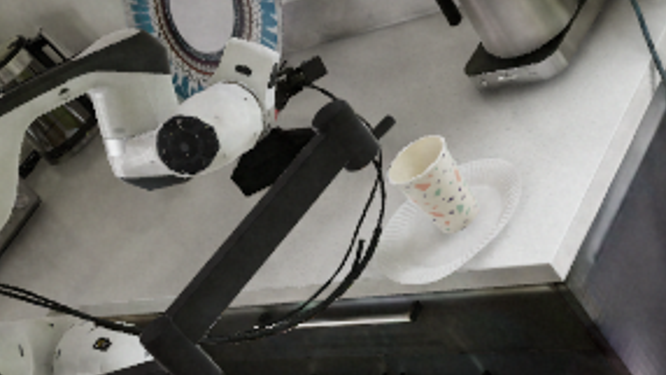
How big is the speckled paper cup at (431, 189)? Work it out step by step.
Physical size ≈ 13.2 cm
Edges: (408, 144), (454, 232)
Size in the image = √((454 - 408)² + (232 - 144)²) = 99 px
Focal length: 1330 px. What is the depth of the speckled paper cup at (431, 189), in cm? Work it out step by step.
Distance from the camera = focal length · physical size / size in the image = 1330 · 13.2 / 99 = 177.3 cm
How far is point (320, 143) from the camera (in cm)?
89.3
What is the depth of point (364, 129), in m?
0.906
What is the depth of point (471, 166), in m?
1.835
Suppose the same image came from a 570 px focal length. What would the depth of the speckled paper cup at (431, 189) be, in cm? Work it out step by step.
Distance from the camera = focal length · physical size / size in the image = 570 · 13.2 / 99 = 76.0 cm
